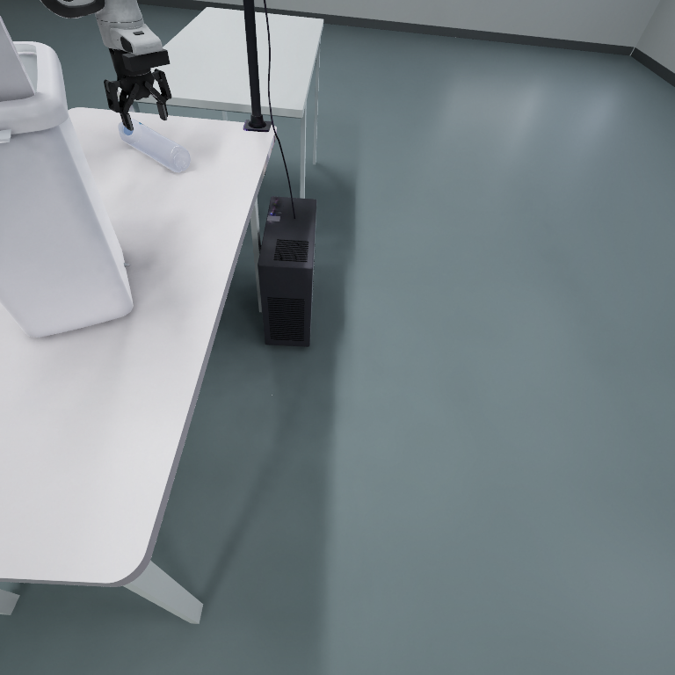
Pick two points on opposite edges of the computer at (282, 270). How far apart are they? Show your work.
True span ≈ 17.9 cm
Edges: (258, 270), (313, 272)
Span in pixels = √((313 − 258)² + (272 − 270)²) = 55 px
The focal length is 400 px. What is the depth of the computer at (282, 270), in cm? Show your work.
Distance = focal length × true span ÷ span in pixels = 400 × 17.9 ÷ 55 = 130.2 cm
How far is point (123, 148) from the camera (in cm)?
105.9
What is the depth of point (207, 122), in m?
1.200
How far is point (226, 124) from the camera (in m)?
1.202
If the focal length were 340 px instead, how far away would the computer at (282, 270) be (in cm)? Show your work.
Distance = focal length × true span ÷ span in pixels = 340 × 17.9 ÷ 55 = 110.7 cm
